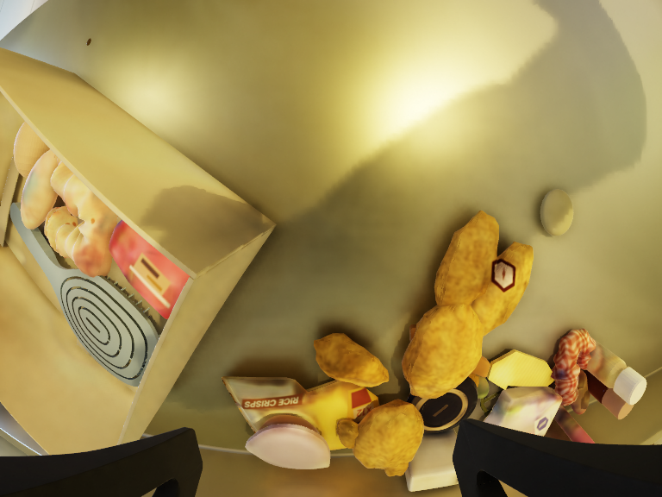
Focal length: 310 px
Input: Give me the range from the camera to the red gingham scrunchie at pixel [565, 383].
Output: Around 224 millimeters
Input: Could you check if the blue hairbrush at pixel [115, 325] is closer to the camera than 120 millimeters? Write 1 for yes and 0 for no.
Output: 0
Input: How far from the camera would you say the golden-brown plush toy at pixel [469, 286] is?
Output: Around 201 millimeters
Input: Guess how far the pink rounded wedge at pixel [282, 448] is from the lens.
Output: Around 218 millimeters
Input: What's the straight distance from the flat yellow slab at pixel [531, 369] over to the pink rounded wedge at pixel [282, 448]?
Output: Around 239 millimeters
